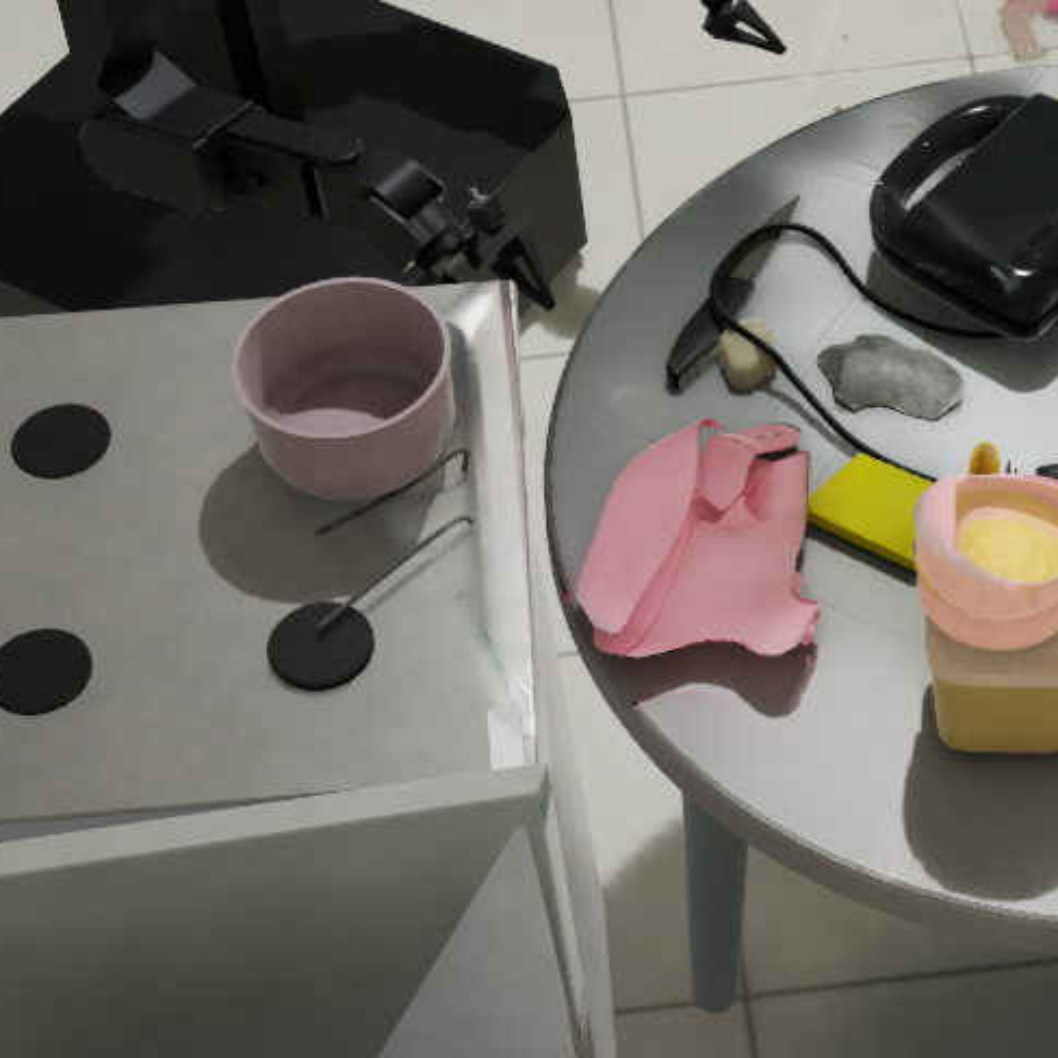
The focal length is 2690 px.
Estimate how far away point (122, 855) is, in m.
1.809
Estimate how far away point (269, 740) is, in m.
1.863
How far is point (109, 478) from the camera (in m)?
2.017
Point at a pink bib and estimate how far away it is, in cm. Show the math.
Position in the image: (653, 538)
Edge pixels: (592, 540), (801, 536)
Apparent size = √((801 − 592)² + (540 − 536)²) = 209 px
True size ≈ 16.5 cm
Distance from the camera = focal length × true size / apparent size = 2690 × 16.5 / 209 = 212.4 cm
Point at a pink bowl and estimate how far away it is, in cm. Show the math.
Position in the image: (1035, 545)
Edge pixels: (1004, 475), (1004, 649)
Apparent size = 649 − 475 = 174 px
True size ≈ 13.0 cm
Distance from the camera = focal length × true size / apparent size = 2690 × 13.0 / 174 = 201.0 cm
